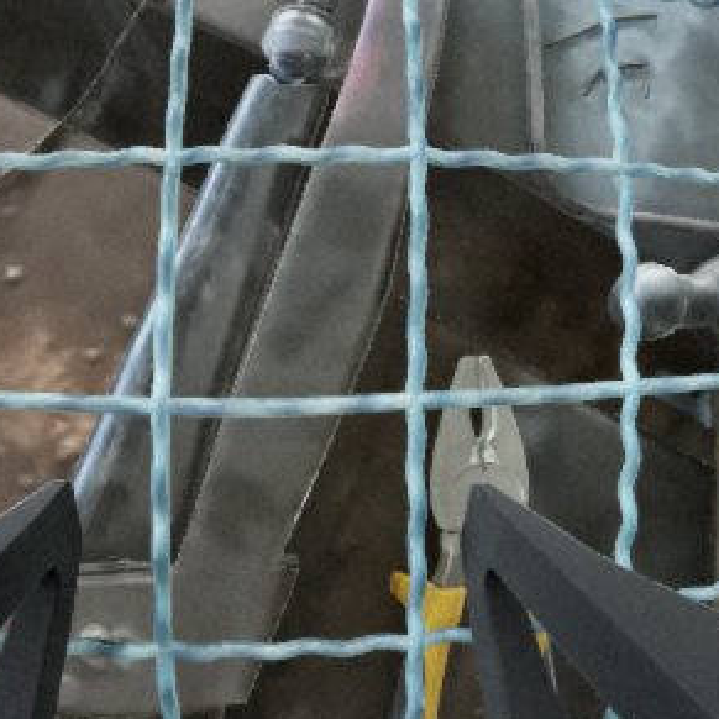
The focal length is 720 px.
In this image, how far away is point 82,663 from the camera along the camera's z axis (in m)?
0.18

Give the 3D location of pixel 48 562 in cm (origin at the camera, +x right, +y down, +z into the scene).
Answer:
(-4.4, 3.0, 9.4)

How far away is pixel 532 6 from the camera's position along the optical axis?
9.99 inches

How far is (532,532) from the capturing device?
93 millimetres

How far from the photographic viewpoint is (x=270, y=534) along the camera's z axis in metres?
0.19

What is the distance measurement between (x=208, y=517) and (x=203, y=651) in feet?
0.29

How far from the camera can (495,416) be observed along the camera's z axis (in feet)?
0.73

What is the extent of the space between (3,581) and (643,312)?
204mm

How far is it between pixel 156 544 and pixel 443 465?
125 mm

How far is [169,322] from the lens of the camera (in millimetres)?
109

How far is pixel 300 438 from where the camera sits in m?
0.19

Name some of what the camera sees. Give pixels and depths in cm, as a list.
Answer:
- light blue wire mesh (562,394): 12.1 cm

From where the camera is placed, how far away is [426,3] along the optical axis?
0.761 ft

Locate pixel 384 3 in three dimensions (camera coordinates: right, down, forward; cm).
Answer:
(1.1, -12.4, 23.0)

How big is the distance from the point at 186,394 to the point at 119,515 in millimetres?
41
